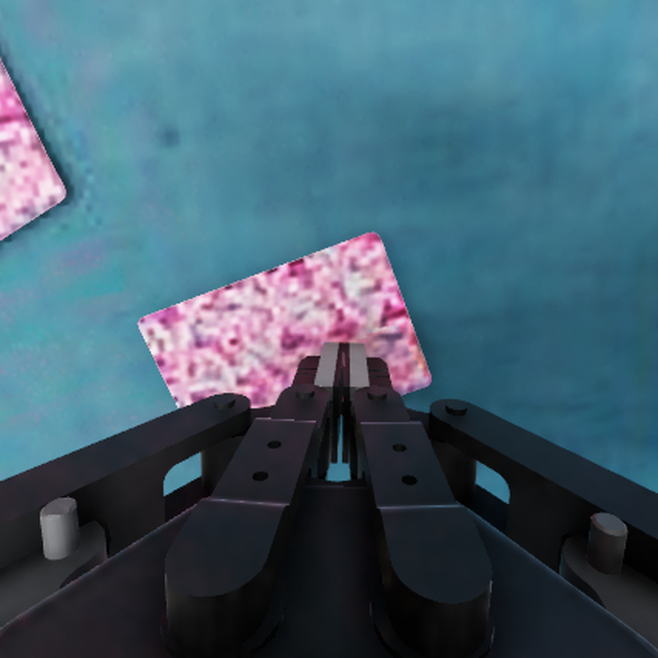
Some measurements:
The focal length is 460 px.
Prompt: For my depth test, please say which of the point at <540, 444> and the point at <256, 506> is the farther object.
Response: the point at <540, 444>

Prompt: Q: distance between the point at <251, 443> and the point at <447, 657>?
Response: around 44 mm

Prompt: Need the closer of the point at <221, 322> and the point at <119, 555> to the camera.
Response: the point at <119, 555>

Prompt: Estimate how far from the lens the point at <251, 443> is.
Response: around 86 mm

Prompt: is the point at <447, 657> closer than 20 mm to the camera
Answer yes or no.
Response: no

